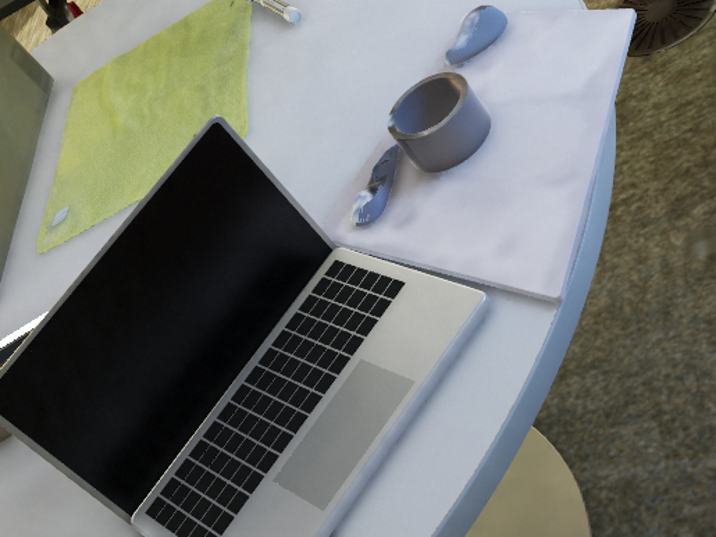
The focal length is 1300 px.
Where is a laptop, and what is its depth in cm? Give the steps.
Location: (163, 355)
Edges: (93, 258), (381, 461)
Apparent size = √((381 - 93)² + (461 - 258)²) = 352 px
Physical size ≈ 30.6 cm
Distance from the camera = focal length · physical size / apparent size = 1300 · 30.6 / 352 = 113.0 cm
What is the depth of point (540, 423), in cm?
194.8
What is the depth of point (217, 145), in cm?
118.1
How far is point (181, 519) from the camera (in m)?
1.135
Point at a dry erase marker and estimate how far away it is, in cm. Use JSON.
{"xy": [269, 4], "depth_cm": 166.2}
